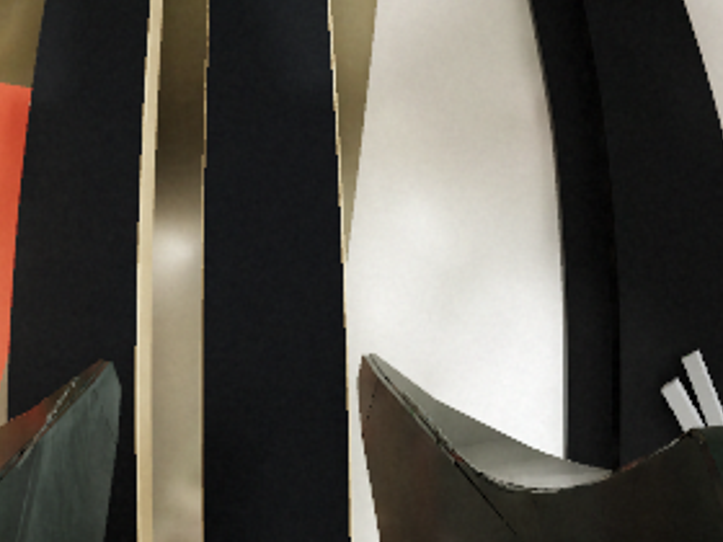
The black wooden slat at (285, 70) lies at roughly 8.2 inches from the camera.
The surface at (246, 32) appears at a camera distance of 8.4 inches.
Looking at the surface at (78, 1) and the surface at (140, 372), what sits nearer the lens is the surface at (140, 372).
